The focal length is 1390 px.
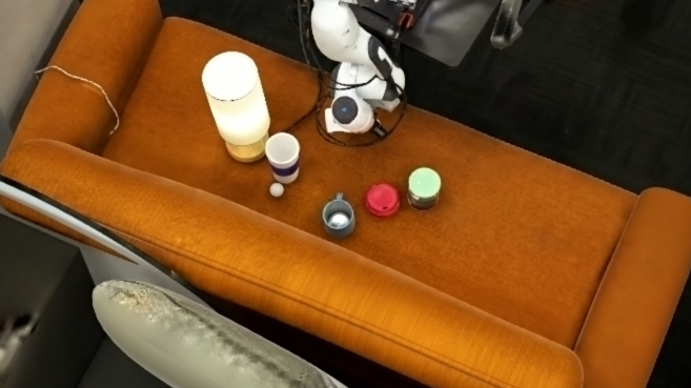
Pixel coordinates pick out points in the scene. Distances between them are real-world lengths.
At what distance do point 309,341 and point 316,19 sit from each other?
976 millimetres

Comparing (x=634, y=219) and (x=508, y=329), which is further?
(x=634, y=219)

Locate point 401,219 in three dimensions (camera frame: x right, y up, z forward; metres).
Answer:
(0.150, -0.068, 3.734)

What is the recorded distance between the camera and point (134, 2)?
12.730ft

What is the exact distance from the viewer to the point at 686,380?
13.130 feet

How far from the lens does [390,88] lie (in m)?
3.500

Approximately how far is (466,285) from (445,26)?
0.682 m

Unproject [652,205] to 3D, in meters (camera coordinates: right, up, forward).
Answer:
(0.795, -0.030, 3.594)

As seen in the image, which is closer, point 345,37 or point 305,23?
point 345,37

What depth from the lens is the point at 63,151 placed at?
3.408 m

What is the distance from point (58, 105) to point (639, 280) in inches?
62.72

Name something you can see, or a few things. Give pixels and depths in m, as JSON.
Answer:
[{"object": "white table lamp", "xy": [247, 115], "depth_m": 3.552}, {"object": "blue cup", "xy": [332, 213], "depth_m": 3.728}, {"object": "white cup", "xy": [287, 158], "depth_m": 3.783}]

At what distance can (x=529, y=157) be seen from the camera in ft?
12.564

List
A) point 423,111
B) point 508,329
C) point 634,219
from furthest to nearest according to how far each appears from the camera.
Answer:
point 423,111 → point 634,219 → point 508,329

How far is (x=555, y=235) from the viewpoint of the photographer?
370.8 centimetres

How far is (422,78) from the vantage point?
4447 mm

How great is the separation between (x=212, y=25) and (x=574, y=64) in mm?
1178

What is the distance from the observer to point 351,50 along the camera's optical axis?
10.926ft
